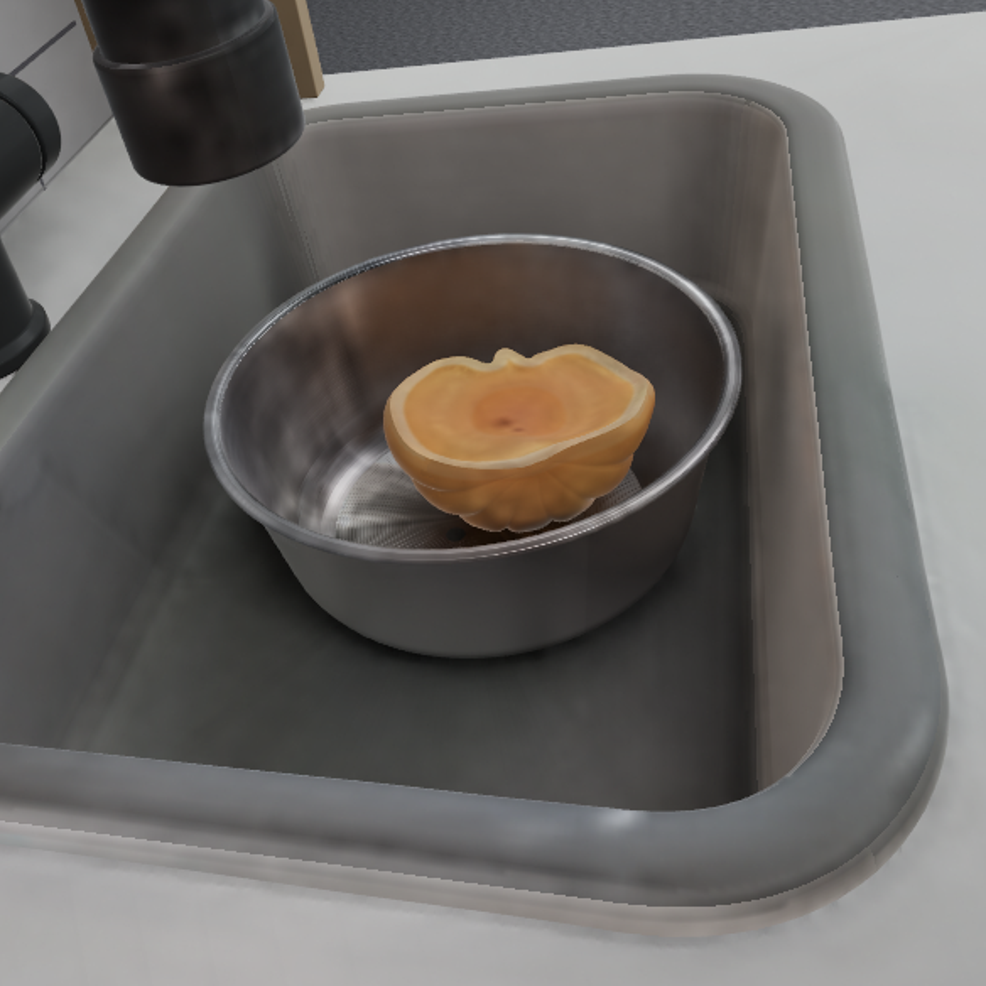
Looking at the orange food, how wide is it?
about 5.7cm
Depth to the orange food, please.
about 25.2cm
